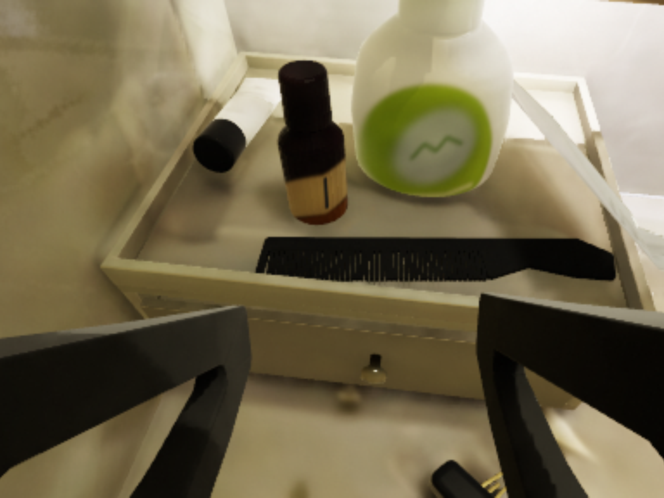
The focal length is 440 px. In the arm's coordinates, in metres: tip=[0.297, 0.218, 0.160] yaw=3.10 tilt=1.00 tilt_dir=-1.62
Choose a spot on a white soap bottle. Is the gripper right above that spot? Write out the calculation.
White soap bottle: at (426, 104)
Spot straight below the gripper: (372, 494)
Offset right in the image ≈ 0.023 m
Offset up in the image ≈ 0.133 m
Image right, in the arm's axes = (cos(yaw), sin(yaw)) = (cos(3.10), sin(3.10)) = (-0.999, 0.042)
Image up, in the arm's axes = (-sin(yaw), cos(yaw)) = (-0.042, -0.999)
Move = offset right × image right + offset up × image up = 0.023 × (-0.999, 0.042) + 0.133 × (-0.042, -0.999) = (-0.029, -0.132) m
Target = tip + move = (0.297, 0.218) + (-0.029, -0.132) = (0.268, 0.086) m
Distance to move = √((-0.029)² + (-0.132)²) = 0.135 m
Lined up (within 0.02 m)? 0.135 ≥ 0.02, so no
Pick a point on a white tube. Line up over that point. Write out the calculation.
White tube: at (248, 113)
Spot straight below the gripper: (372, 494)
Offset right in the image ≈ -0.080 m
Offset up in the image ≈ 0.187 m
Image right, in the arm's axes = (cos(yaw), sin(yaw)) = (cos(3.10), sin(3.10)) = (-0.999, 0.042)
Image up, in the arm's axes = (-sin(yaw), cos(yaw)) = (-0.042, -0.999)
Move = offset right × image right + offset up × image up = -0.080 × (-0.999, 0.042) + 0.187 × (-0.042, -0.999) = (0.072, -0.190) m
Target = tip + move = (0.297, 0.218) + (0.072, -0.190) = (0.369, 0.028) m
Distance to move = √(0.072² + (-0.190)²) = 0.203 m
Lined up before moving (within 0.02 m)? 0.203 ≥ 0.02, so no
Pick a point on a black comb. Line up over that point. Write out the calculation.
Black comb: at (574, 258)
Spot straight below the gripper: (372, 494)
Offset right in the image ≈ 0.101 m
Offset up in the image ≈ 0.089 m
Image right, in the arm's axes = (cos(yaw), sin(yaw)) = (cos(3.10), sin(3.10)) = (-0.999, 0.042)
Image up, in the arm's axes = (-sin(yaw), cos(yaw)) = (-0.042, -0.999)
Move = offset right × image right + offset up × image up = 0.101 × (-0.999, 0.042) + 0.089 × (-0.042, -0.999) = (-0.105, -0.085) m
Target = tip + move = (0.297, 0.218) + (-0.105, -0.085) = (0.192, 0.133) m
Distance to move = √((-0.105)² + (-0.085)²) = 0.135 m
Lined up before moving (within 0.02 m)? 0.135 ≥ 0.02, so no
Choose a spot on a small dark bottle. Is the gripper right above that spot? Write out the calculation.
Small dark bottle: at (325, 173)
Spot straight below the gripper: (372, 494)
Offset right in the image ≈ -0.024 m
Offset up in the image ≈ 0.113 m
Image right, in the arm's axes = (cos(yaw), sin(yaw)) = (cos(3.10), sin(3.10)) = (-0.999, 0.042)
Image up, in the arm's axes = (-sin(yaw), cos(yaw)) = (-0.042, -0.999)
Move = offset right × image right + offset up × image up = -0.024 × (-0.999, 0.042) + 0.113 × (-0.042, -0.999) = (0.019, -0.114) m
Target = tip + move = (0.297, 0.218) + (0.019, -0.114) = (0.316, 0.104) m
Distance to move = √(0.019² + (-0.114)²) = 0.116 m
Lined up (within 0.02 m)? 0.116 ≥ 0.02, so no
